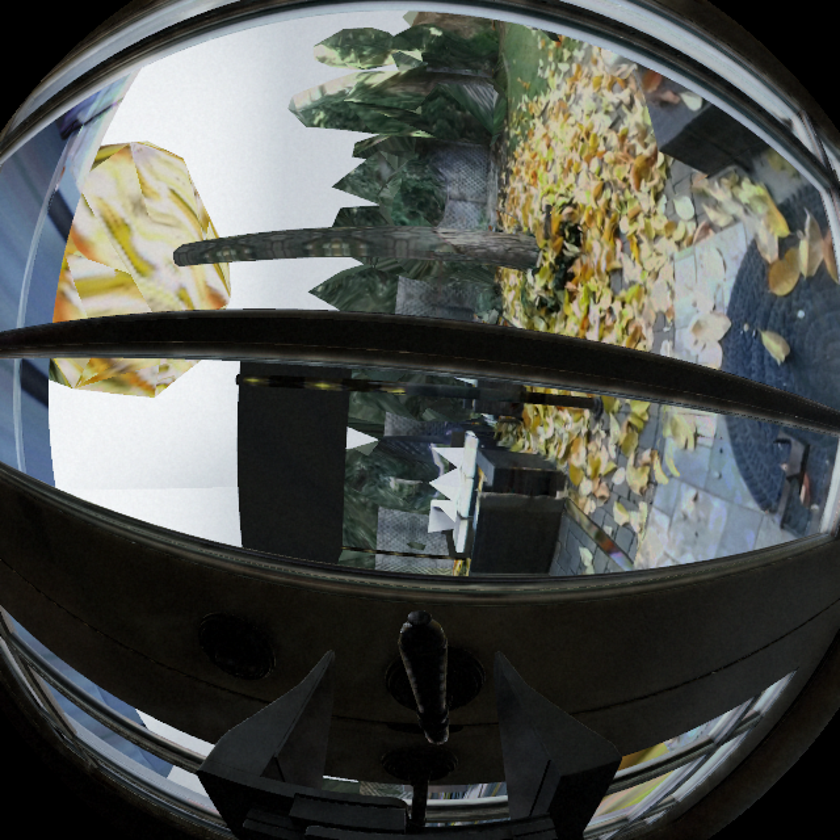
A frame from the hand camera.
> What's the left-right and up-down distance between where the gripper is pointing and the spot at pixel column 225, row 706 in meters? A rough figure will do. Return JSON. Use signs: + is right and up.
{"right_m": -0.17, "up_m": -0.14}
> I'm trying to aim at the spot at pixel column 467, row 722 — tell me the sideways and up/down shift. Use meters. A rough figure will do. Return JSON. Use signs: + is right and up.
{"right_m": 0.04, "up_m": -0.12}
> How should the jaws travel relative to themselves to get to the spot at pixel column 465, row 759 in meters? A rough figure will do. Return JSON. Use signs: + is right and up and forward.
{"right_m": 0.04, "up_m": -0.19, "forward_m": 0.09}
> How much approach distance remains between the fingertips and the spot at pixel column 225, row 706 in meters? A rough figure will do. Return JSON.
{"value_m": 0.08}
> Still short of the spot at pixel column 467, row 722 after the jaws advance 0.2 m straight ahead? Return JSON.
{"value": false}
